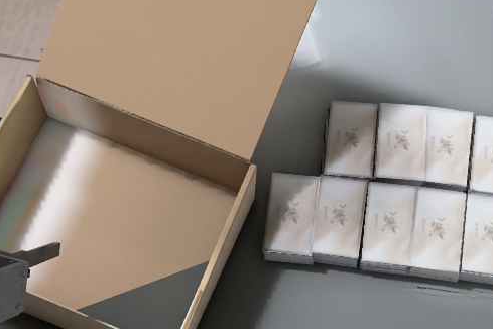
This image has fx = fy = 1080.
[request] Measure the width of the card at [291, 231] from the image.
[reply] 0.050m
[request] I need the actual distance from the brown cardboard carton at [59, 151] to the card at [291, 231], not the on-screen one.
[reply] 0.272m
